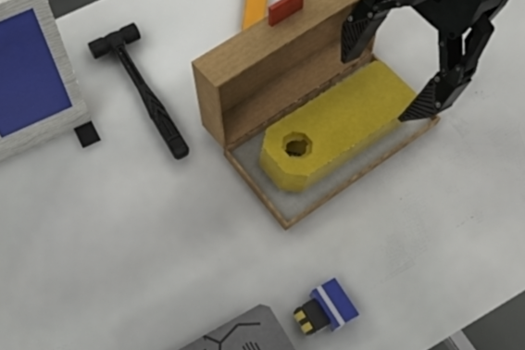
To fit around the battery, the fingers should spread 5.7 cm.
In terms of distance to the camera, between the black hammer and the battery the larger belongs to the black hammer.
